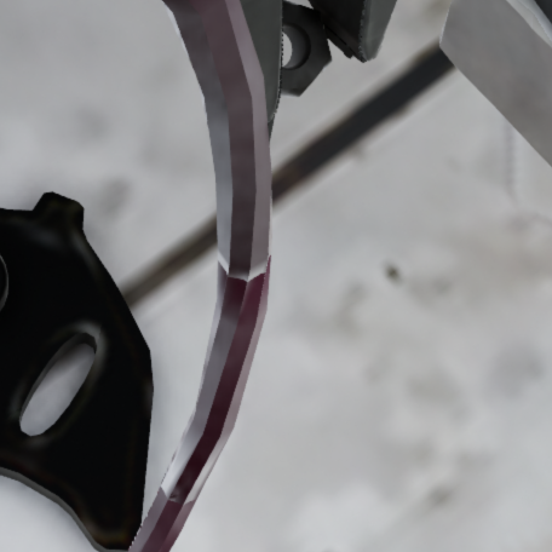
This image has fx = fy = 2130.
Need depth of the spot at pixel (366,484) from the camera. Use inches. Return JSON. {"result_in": 17.9}
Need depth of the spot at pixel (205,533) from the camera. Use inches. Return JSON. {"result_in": 17.6}
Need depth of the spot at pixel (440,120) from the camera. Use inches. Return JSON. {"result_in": 18.9}
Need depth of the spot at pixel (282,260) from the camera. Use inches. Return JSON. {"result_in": 18.3}
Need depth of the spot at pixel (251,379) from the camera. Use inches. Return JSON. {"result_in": 18.0}
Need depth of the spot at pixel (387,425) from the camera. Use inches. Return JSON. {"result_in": 18.0}
